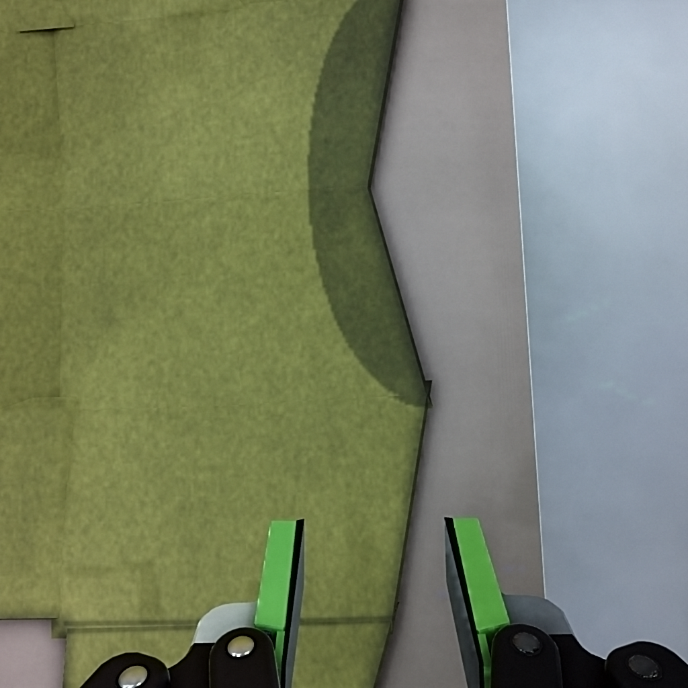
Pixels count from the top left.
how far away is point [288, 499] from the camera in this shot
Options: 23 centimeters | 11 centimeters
23 centimeters

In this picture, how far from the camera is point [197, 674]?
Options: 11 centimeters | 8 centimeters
11 centimeters

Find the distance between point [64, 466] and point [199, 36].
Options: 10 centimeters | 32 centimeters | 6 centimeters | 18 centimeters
18 centimeters

